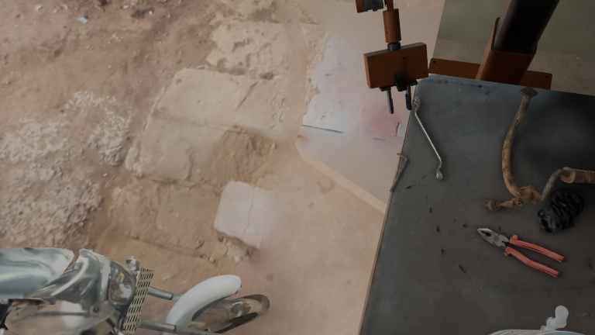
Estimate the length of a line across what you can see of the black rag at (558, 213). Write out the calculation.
Real span ≈ 13.4 cm
Endpoints: (547, 231), (575, 190)
Apparent span = sqrt((575 - 547)^2 + (231 - 190)^2) = 50 px
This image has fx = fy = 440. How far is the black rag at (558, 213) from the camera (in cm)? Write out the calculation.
Distance = focal length * real span / apparent span = 440 * 13.4 / 50 = 117.9 cm
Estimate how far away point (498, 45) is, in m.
1.467
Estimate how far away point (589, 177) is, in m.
1.135
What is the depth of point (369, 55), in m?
1.156
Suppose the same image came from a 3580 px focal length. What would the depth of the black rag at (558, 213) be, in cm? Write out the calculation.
Distance = focal length * real span / apparent span = 3580 * 13.4 / 50 = 959.4 cm
